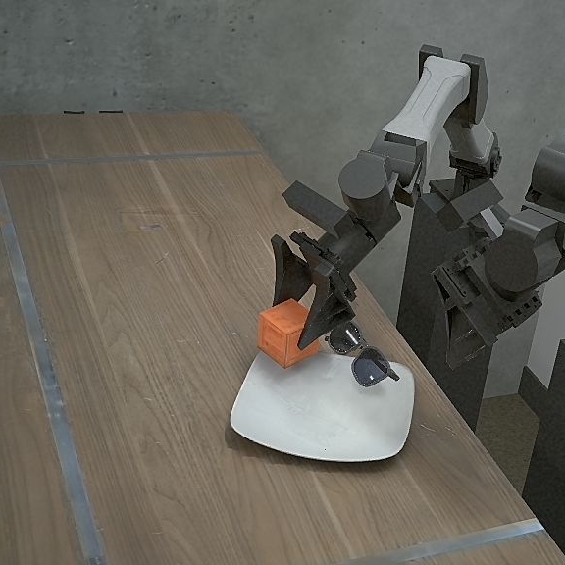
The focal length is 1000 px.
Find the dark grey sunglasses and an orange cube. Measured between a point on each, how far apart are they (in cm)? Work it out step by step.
Dark grey sunglasses: pixel (376, 367), depth ≈ 125.6 cm
Orange cube: pixel (282, 333), depth ≈ 121.0 cm
Offset across the image ≈ 11.9 cm
Depth offset = 125.6 - 121.0 = 4.6 cm
Straight-line distance = sqrt(offset across the image^2 + depth offset^2) = sqrt(11.9^2 + 4.6^2) = 12.8 cm
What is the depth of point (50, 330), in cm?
129.1
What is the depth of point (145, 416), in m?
1.167
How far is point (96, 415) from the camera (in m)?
1.156
